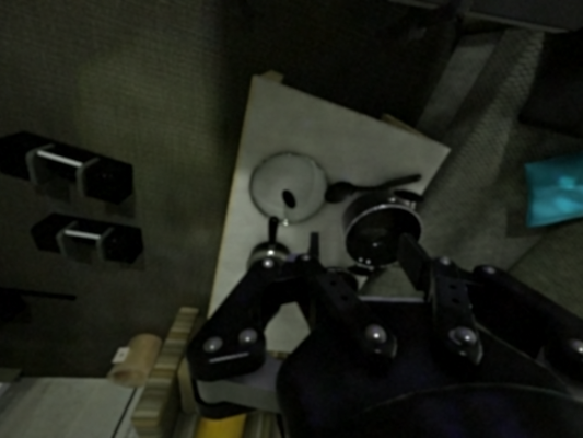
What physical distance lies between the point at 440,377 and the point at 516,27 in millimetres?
932

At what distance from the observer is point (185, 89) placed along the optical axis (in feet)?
3.171

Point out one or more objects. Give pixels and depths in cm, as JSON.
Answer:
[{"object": "black serving spoon", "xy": [336, 192], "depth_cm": 68.4}, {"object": "big pot", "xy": [381, 226], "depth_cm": 75.6}, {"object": "clear glass lid", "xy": [301, 195], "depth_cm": 67.0}, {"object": "small black saucepan", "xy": [272, 225], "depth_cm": 64.4}]

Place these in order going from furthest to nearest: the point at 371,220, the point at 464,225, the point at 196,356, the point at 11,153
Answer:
1. the point at 11,153
2. the point at 464,225
3. the point at 371,220
4. the point at 196,356

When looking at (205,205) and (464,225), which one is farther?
(205,205)

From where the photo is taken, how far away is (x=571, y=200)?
0.611m

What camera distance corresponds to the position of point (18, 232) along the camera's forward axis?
138.0 centimetres

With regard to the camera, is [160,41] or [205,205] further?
[205,205]

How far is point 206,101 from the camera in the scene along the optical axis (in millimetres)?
987

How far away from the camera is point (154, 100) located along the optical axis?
39.11 inches

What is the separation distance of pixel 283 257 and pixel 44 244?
1245 millimetres

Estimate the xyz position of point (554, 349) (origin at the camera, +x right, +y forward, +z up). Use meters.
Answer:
(0.085, 0.069, -0.042)

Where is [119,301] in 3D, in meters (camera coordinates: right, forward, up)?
(-1.123, 1.695, -0.549)

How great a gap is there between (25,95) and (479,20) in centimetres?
162.9

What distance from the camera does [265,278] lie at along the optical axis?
0.351 feet

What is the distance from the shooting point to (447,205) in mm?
757

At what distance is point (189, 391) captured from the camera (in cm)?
143.7

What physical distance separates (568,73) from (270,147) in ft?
2.299
